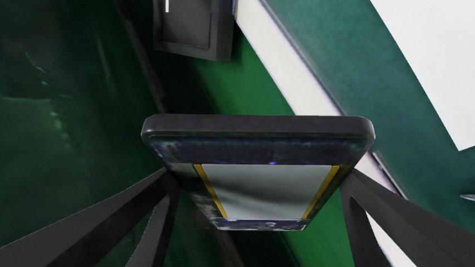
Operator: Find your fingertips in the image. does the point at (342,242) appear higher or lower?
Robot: lower
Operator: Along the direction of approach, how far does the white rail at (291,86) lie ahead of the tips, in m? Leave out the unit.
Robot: 0.186
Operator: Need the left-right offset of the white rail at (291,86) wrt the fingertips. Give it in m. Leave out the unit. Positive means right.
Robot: 0.034
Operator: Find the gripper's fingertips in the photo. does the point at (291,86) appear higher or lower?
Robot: higher
